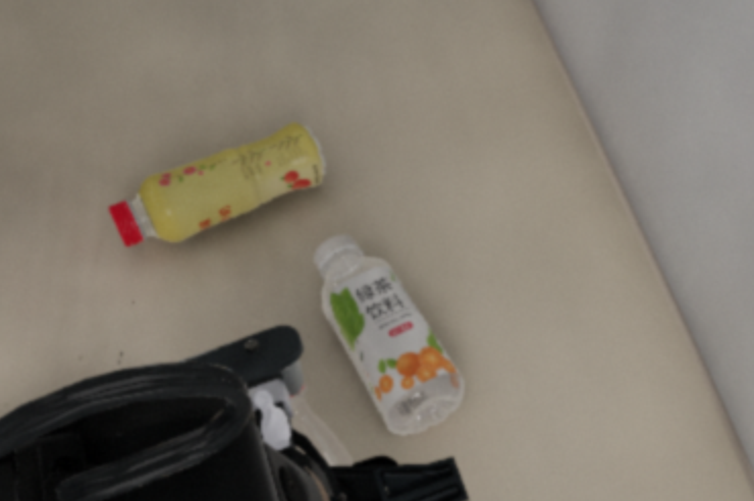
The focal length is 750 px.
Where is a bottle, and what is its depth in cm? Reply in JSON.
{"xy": [371, 318], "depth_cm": 57.8}
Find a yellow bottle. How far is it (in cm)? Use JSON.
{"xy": [176, 192], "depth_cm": 64.7}
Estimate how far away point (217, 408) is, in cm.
20.3
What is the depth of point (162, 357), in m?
0.619
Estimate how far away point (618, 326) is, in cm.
65.1
